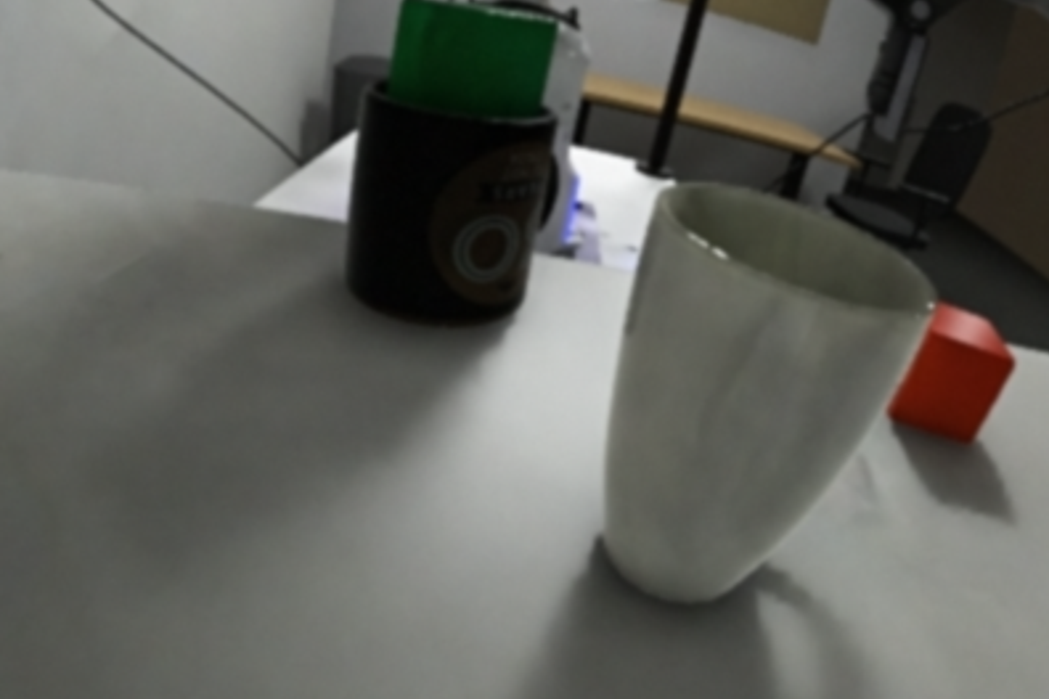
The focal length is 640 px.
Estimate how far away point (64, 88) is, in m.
0.97
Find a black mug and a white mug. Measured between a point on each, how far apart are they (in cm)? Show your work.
Black mug: at (425, 239), depth ≈ 24.8 cm
White mug: at (811, 326), depth ≈ 11.1 cm
Offset in the image plane ≈ 10.8 cm
Depth offset = 24.8 - 11.1 = 13.7 cm
Straight-line distance = √(offset in the image plane² + depth offset²) = √(10.8² + 13.7²) = 17.4 cm
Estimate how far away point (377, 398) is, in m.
0.22
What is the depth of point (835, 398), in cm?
11.8
